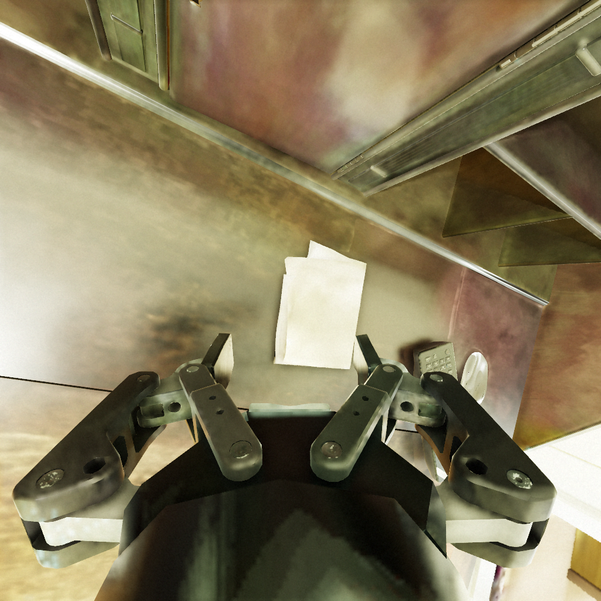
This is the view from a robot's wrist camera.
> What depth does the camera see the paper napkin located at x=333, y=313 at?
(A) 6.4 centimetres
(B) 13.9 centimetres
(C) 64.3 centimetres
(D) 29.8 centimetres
(D) 29.8 centimetres
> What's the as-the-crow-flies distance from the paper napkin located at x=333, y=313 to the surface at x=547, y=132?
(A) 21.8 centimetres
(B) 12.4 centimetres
(A) 21.8 centimetres
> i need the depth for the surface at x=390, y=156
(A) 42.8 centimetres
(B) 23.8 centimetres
(B) 23.8 centimetres
